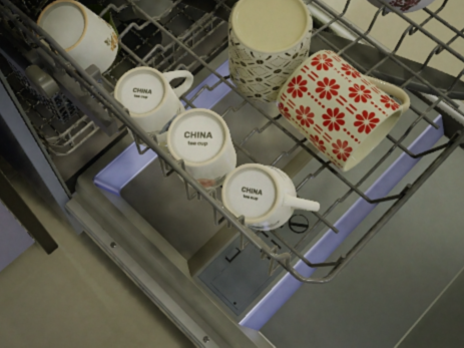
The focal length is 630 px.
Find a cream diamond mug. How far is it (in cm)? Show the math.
Position in the image: (269, 42)
Edges: (228, 45), (309, 45)
Size in pixels = 309 − 228 = 81 px
Actual size ≈ 7.7 cm
Distance from the camera = focal length × actual size / size in pixels = 630 × 7.7 / 81 = 59.9 cm
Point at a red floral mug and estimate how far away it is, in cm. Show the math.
Position in the image: (340, 116)
Edges: (306, 139), (365, 76)
Size in pixels = √((365 − 306)² + (139 − 76)²) = 86 px
Actual size ≈ 8.0 cm
Distance from the camera = focal length × actual size / size in pixels = 630 × 8.0 / 86 = 58.6 cm
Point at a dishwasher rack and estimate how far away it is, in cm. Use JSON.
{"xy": [38, 132], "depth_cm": 98.1}
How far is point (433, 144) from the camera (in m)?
1.016
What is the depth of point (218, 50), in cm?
108.7
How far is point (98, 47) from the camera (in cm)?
64.4
